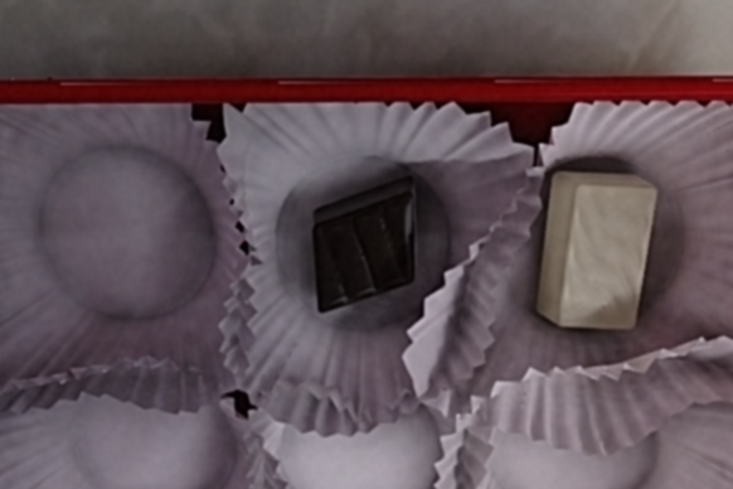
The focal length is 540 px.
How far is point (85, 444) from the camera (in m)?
0.147
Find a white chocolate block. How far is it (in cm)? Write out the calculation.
Position in the image: (583, 212)
Edges: (587, 327), (605, 173)
Span in pixels = sqrt((605 - 587)^2 + (327 - 173)^2) = 155 px
Actual span ≈ 3.5 cm
Depth = focal length * actual span / span in pixels = 540 * 3.5 / 155 = 12.2 cm
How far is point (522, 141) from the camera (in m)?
0.129
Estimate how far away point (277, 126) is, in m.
0.109
